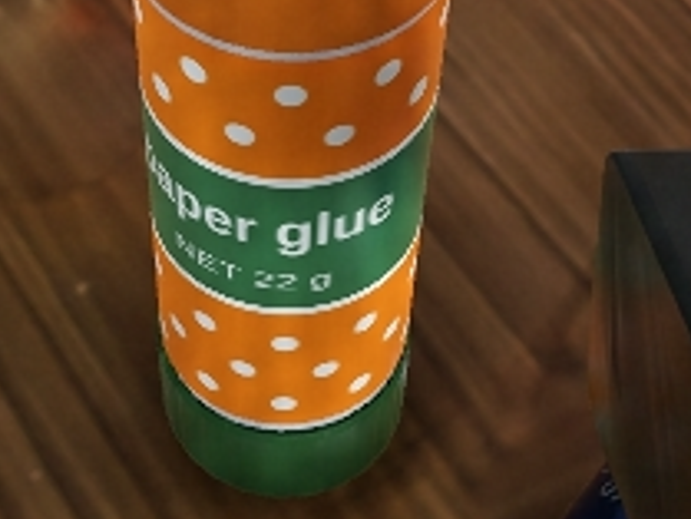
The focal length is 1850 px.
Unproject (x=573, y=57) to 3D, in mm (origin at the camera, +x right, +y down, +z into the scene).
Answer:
(30, -27, 243)

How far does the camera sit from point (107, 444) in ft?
0.691

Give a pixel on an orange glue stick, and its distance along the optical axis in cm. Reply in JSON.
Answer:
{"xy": [252, 223], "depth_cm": 16.2}

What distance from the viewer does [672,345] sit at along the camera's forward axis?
0.397 ft

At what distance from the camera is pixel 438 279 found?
0.224m

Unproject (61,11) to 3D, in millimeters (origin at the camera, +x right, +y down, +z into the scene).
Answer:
(-38, -33, 244)

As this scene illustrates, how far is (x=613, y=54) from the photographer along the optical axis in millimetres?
244

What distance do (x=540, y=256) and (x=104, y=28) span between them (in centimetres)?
6.6

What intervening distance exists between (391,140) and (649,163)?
1.04 inches

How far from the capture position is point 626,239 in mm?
135

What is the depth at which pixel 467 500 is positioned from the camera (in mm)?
209

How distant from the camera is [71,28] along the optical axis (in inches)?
9.56

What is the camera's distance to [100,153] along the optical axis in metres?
0.232
